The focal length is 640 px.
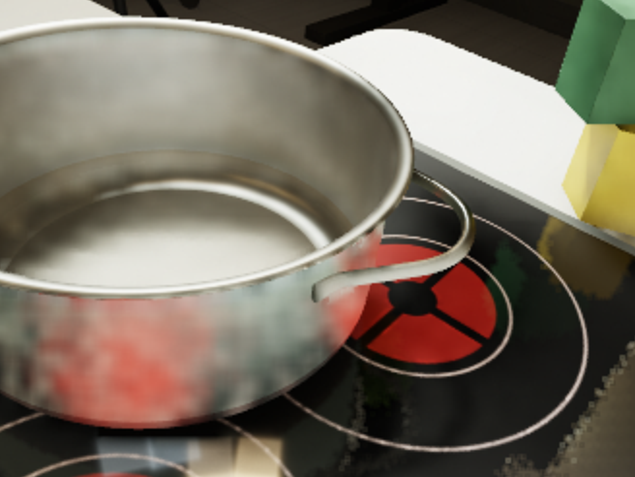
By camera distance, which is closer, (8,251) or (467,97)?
(8,251)

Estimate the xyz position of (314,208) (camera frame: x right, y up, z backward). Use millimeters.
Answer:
(0, 10, -216)

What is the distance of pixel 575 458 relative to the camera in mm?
151

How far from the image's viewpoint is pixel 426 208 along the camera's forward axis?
230 mm

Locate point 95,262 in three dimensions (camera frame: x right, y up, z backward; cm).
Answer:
(-6.3, -0.7, -19.1)

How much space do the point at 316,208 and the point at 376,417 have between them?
8.1cm

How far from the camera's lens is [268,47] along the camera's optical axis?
20.1 centimetres

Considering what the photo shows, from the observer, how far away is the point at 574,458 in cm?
15.1

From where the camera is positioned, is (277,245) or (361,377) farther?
(277,245)

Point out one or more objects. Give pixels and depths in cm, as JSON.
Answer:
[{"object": "green block", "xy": [610, 55], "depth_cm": 20.1}, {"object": "pot", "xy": [182, 173], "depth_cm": 22.7}, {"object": "yellow block", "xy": [610, 171], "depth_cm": 22.4}]

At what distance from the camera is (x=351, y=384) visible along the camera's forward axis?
16.4 cm

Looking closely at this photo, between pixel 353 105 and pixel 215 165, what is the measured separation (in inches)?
2.47

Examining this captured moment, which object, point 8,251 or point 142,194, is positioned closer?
point 8,251

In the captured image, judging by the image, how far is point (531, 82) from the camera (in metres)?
0.338

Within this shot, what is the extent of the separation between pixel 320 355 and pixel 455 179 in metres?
0.119

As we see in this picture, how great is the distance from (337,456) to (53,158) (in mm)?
129

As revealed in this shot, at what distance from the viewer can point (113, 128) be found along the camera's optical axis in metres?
0.216

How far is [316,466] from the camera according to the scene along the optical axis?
14.5 centimetres
